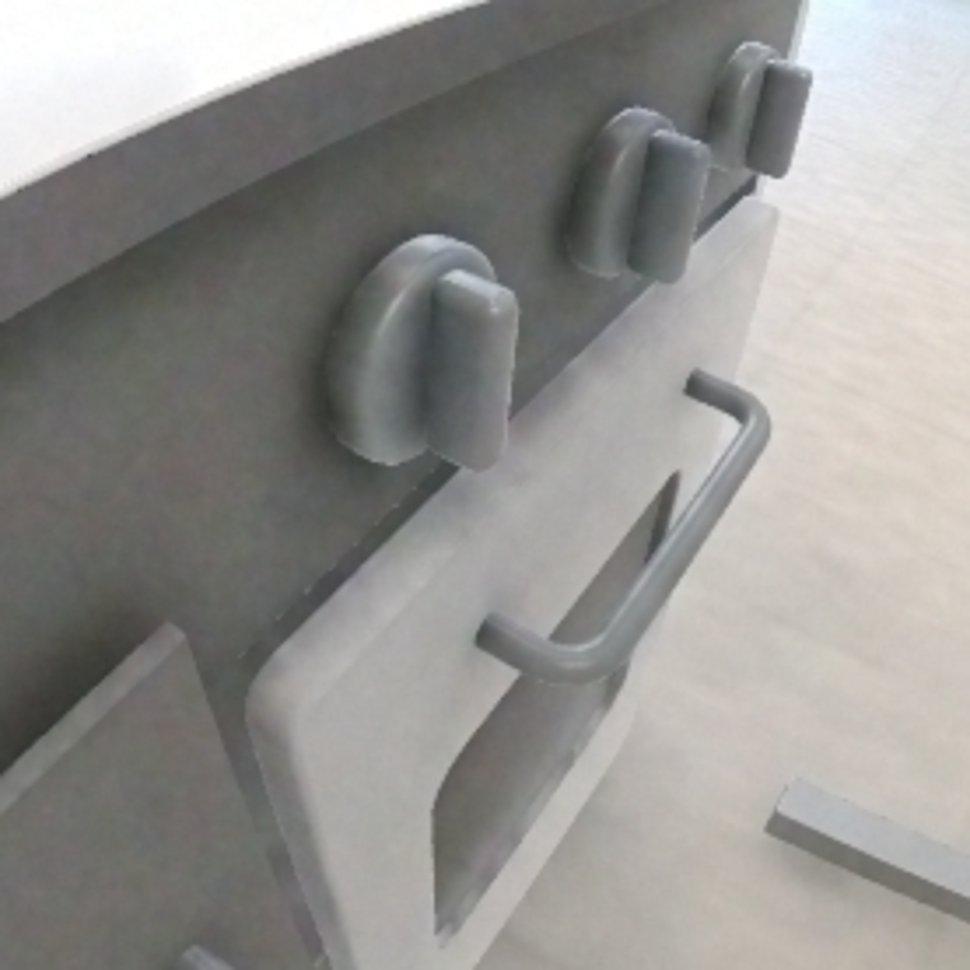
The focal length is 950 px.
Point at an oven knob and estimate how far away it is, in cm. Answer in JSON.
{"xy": [411, 320], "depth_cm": 13.2}
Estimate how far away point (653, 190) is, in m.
0.19
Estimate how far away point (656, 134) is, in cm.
18.5
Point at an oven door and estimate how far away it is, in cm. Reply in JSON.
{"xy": [544, 670], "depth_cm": 19.8}
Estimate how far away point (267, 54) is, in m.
0.09
